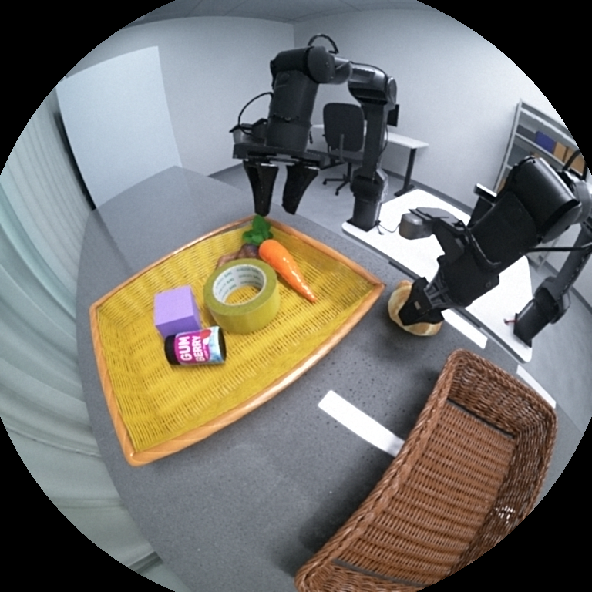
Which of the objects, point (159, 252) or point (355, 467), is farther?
point (159, 252)

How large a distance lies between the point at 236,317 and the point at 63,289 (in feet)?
1.745

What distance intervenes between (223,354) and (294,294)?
0.143 m

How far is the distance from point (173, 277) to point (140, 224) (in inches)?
16.34

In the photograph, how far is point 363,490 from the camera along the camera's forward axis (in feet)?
0.554

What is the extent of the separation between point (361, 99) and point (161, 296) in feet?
1.893

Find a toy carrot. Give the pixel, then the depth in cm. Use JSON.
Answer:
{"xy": [260, 234], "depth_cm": 38.6}

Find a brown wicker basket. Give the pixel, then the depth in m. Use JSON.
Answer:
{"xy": [425, 425], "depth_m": 0.162}

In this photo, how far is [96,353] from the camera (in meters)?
0.194

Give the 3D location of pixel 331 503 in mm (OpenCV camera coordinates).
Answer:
(38, 227, 162)

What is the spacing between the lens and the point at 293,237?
1.182 feet

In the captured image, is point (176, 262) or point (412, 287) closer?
point (412, 287)

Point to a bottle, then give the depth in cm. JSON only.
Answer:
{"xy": [202, 345], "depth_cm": 24.0}

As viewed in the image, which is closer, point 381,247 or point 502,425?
point 502,425

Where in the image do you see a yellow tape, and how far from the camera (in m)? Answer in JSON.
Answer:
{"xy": [226, 318], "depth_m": 0.274}

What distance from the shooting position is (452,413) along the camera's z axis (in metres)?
0.203

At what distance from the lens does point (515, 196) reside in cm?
10.5

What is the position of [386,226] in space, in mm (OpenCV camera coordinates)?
(292, -225, 645)

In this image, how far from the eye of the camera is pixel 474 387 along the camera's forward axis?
0.197 meters

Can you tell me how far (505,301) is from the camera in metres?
0.444

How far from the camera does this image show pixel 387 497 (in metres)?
0.137
